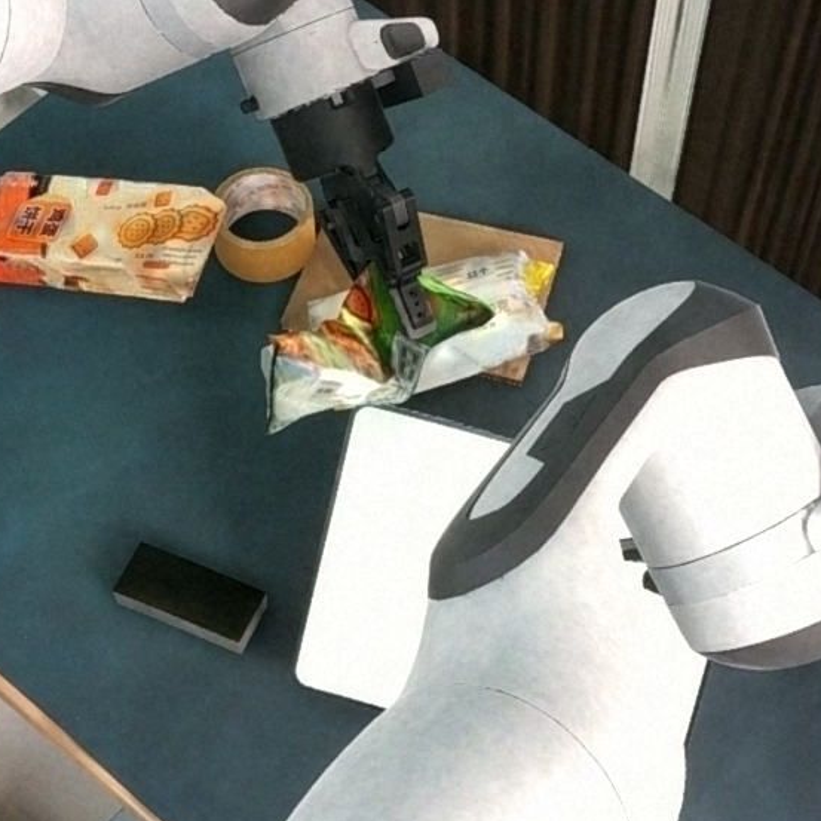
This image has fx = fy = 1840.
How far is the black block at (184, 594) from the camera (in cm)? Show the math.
Real span ≈ 11.3 cm
Edges: (124, 569), (256, 624)
Span in the image = √((256 − 124)² + (624 − 569)²) = 143 px
Distance = focal length × real span / span in the image = 1840 × 11.3 / 143 = 145.4 cm
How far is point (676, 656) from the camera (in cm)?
132.2
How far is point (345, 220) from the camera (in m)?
1.25
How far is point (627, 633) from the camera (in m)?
0.67
